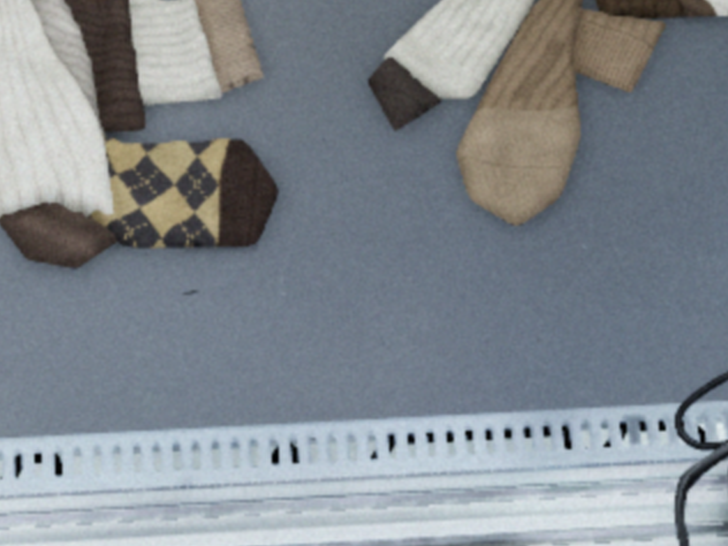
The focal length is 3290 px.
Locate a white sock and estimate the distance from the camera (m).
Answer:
(38,143), 1.931 m

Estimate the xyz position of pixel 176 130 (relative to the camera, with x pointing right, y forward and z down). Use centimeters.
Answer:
(-11.2, 196.2, -8.5)

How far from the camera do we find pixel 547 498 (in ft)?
5.962

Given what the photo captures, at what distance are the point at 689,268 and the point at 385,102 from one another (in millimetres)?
211

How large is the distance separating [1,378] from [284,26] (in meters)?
0.305

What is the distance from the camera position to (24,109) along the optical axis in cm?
194.9

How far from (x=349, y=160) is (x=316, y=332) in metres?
0.126

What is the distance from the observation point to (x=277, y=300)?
1.892m

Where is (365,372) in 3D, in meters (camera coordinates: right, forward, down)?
(0.001, 1.865, 0.056)

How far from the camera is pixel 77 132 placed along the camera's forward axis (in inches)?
76.43

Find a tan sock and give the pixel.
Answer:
[517, 153]

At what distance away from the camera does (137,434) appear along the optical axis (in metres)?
1.830

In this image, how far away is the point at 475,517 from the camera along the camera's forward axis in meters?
1.808

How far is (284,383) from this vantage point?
1.859 meters

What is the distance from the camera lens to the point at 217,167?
76.24 inches

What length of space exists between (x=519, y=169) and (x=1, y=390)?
0.336m
